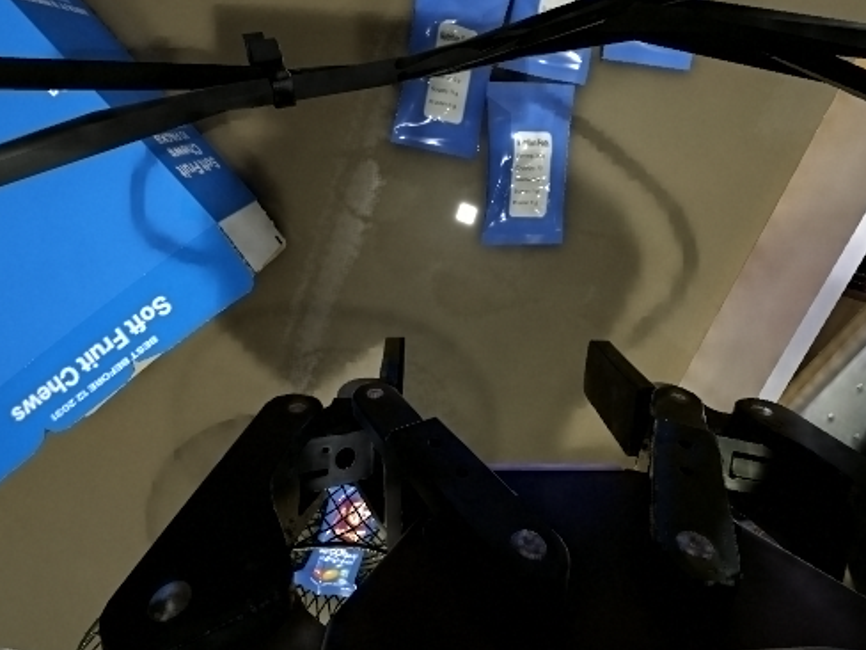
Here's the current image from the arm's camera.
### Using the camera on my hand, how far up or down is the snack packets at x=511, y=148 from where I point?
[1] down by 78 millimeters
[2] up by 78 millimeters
[2] up by 78 millimeters

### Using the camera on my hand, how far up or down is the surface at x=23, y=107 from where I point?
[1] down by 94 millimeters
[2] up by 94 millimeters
[2] up by 94 millimeters

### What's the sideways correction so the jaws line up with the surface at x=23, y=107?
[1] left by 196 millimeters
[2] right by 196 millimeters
[1] left by 196 millimeters

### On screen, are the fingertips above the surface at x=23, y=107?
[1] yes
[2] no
[2] no

